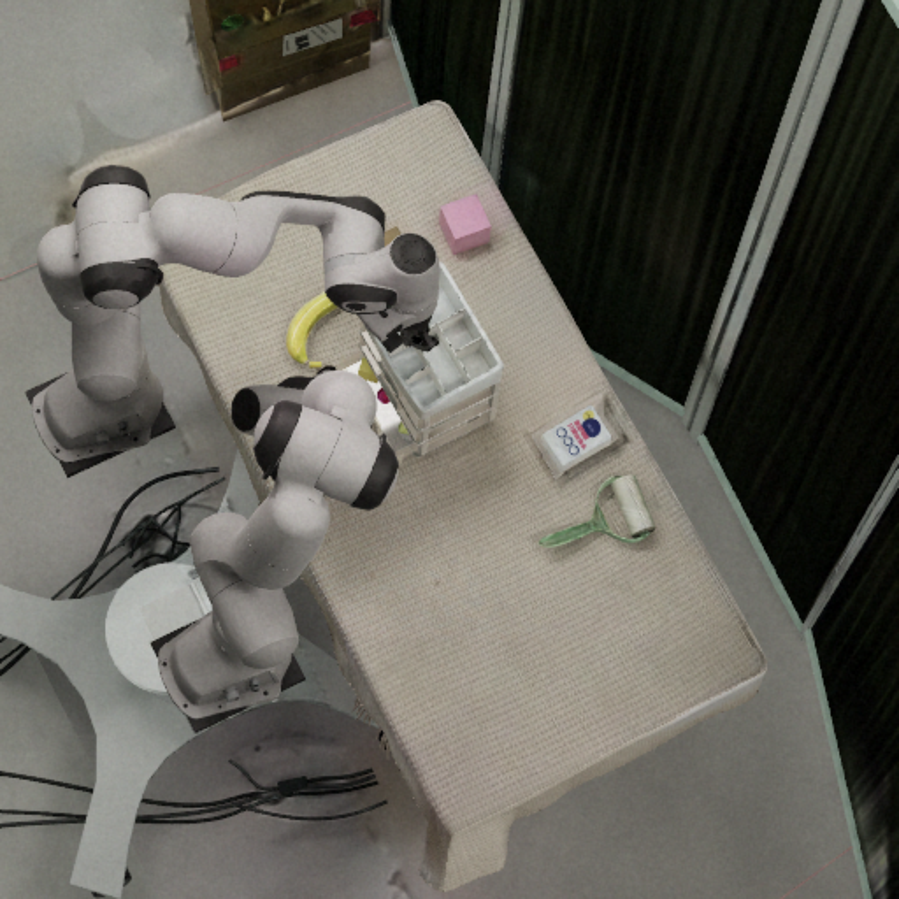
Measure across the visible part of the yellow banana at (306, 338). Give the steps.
Real size ≈ 12.5 cm
Opposite edges: (300, 363), (318, 295)
Size in pixels = √((318 - 300)² + (363 - 295)²) = 70 px
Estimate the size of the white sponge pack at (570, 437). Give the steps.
Real size ≈ 12.8 cm
Opposite edges: (542, 455), (605, 416)
Size in pixels = √((605 - 542)² + (455 - 416)²) = 74 px
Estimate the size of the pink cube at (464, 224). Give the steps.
Real size ≈ 8.7 cm
Opposite edges: (457, 200), (472, 247)
Size in pixels = √((472 - 457)² + (247 - 200)²) = 49 px
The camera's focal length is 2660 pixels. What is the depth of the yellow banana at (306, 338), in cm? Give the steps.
Depth = focal length · real size / size in pixels = 2660 · 12.5 / 70 = 475.0 cm
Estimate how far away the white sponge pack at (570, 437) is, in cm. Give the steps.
Depth = focal length · real size / size in pixels = 2660 · 12.8 / 74 = 460.1 cm
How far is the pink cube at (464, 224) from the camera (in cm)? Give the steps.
Depth = focal length · real size / size in pixels = 2660 · 8.7 / 49 = 472.3 cm
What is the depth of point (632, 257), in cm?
492.5
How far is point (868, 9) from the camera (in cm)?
370.0
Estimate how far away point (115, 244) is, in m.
3.895
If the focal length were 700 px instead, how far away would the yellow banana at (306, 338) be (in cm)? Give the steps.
Depth = focal length · real size / size in pixels = 700 · 12.5 / 70 = 125.0 cm
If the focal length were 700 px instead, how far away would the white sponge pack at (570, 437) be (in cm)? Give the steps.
Depth = focal length · real size / size in pixels = 700 · 12.8 / 74 = 121.1 cm
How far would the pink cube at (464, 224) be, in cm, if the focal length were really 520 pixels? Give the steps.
Depth = focal length · real size / size in pixels = 520 · 8.7 / 49 = 92.3 cm
